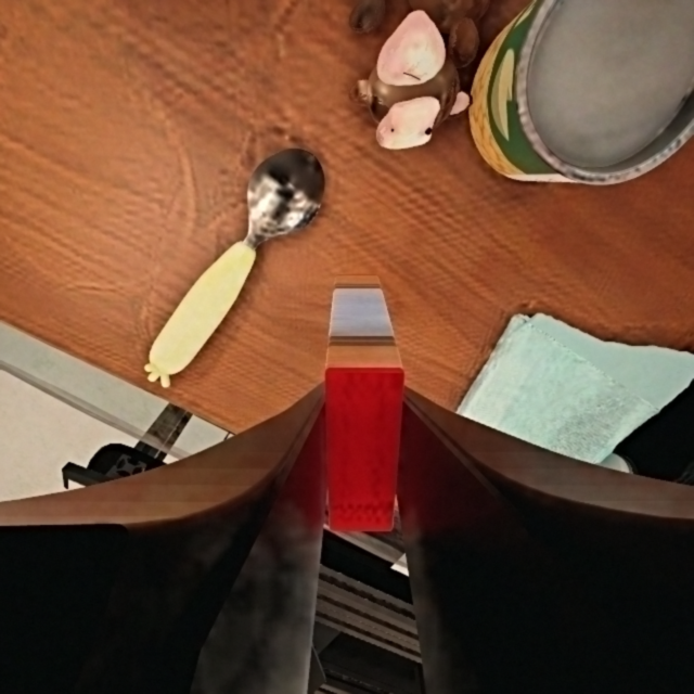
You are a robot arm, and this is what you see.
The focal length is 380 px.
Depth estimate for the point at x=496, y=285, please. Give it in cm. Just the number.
20
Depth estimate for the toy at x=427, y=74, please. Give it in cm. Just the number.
14
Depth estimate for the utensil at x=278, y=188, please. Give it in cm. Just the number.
17
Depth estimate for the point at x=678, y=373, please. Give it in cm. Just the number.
21
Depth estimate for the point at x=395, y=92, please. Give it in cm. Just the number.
14
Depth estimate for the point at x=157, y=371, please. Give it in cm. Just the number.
21
